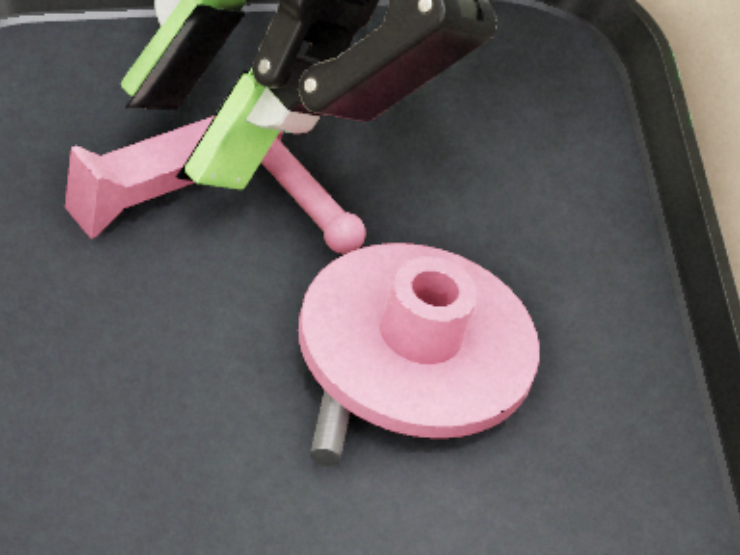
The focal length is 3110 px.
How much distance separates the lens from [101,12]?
1044 millimetres

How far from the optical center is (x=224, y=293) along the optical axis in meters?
0.966

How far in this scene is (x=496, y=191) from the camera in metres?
1.001

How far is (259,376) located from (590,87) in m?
0.168

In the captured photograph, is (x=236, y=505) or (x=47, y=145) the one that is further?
(x=47, y=145)

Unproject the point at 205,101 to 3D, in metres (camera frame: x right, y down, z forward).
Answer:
(-0.054, -0.058, 1.020)

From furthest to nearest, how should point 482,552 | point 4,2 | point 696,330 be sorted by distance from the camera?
1. point 4,2
2. point 696,330
3. point 482,552

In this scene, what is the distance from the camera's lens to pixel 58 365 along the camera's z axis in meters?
0.944

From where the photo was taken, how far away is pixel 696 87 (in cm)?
104.3

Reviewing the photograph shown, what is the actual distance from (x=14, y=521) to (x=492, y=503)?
14.0cm

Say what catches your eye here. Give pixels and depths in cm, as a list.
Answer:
- pin (332, 409): 92.7 cm
- pink disc (369, 342): 93.9 cm
- pink rod (160, 162): 98.1 cm

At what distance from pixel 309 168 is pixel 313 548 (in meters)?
0.151

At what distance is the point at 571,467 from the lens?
0.930 m

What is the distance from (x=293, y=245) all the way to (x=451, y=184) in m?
0.058

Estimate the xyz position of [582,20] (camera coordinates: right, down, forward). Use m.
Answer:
(0.072, -0.087, 1.054)

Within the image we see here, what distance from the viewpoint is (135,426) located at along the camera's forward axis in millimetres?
930

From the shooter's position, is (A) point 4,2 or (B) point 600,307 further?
(A) point 4,2

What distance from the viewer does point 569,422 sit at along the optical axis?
0.941 metres
